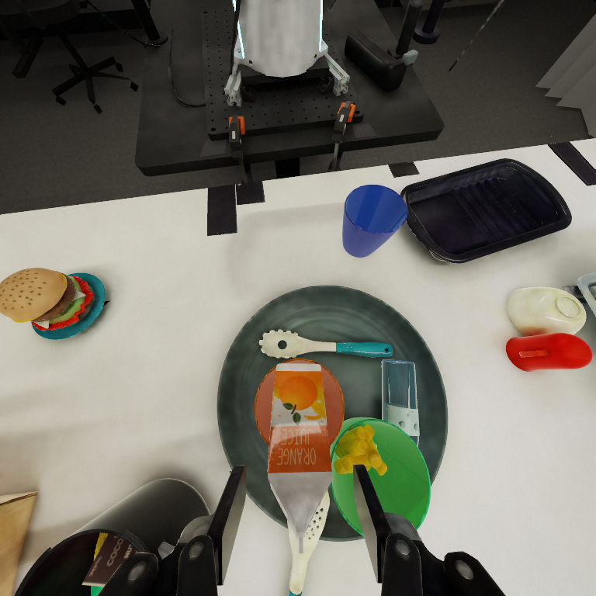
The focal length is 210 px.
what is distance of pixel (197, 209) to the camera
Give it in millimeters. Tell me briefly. Estimated at 358 millimeters.
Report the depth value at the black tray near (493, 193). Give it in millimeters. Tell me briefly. I'd say 362 millimeters.
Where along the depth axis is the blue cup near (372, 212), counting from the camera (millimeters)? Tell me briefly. The depth is 305 millimeters.
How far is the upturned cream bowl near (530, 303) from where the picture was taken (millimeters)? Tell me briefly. Depth: 271 millimeters.
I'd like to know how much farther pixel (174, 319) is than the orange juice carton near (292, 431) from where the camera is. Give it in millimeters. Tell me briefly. Pixel (174, 319) sits 152 millimeters further back.
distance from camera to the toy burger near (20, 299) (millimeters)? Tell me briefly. I'd say 233 millimeters.
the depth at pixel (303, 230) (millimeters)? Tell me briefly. Estimated at 343 millimeters.
